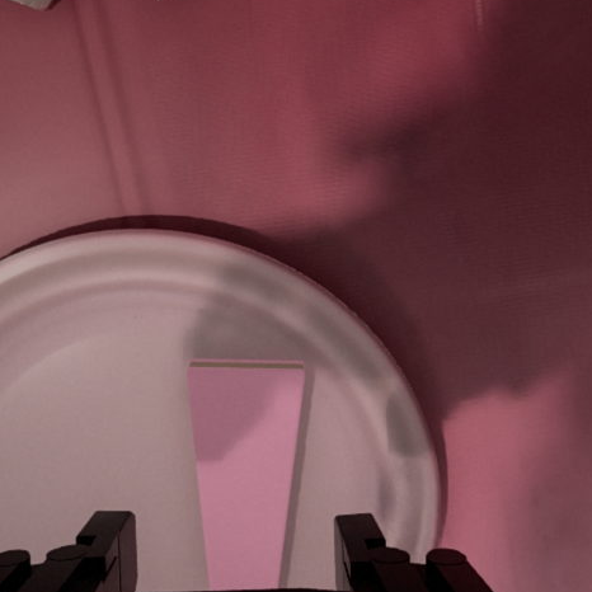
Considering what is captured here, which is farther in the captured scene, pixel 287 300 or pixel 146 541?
pixel 146 541

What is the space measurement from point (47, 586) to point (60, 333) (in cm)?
9.2

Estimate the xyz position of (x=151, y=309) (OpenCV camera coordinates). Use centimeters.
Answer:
(-3.8, 0.3, 21.1)

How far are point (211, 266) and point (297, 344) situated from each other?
31mm

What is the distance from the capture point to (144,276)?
204mm

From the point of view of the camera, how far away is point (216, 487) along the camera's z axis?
0.21 metres

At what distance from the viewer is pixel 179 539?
0.23m

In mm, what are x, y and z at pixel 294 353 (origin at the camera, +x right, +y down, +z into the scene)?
(-1, 15, 214)

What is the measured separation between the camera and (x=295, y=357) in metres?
0.21

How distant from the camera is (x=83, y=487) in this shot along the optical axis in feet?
0.73

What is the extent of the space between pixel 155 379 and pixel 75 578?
81mm

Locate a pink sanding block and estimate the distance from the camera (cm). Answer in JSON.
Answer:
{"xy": [259, 445], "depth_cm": 21.0}

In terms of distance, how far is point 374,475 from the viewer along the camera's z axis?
22.1 cm

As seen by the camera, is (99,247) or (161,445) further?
(161,445)

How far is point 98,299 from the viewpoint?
0.21m

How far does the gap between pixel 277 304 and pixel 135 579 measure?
0.07m

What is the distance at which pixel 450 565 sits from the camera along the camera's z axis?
0.467 ft
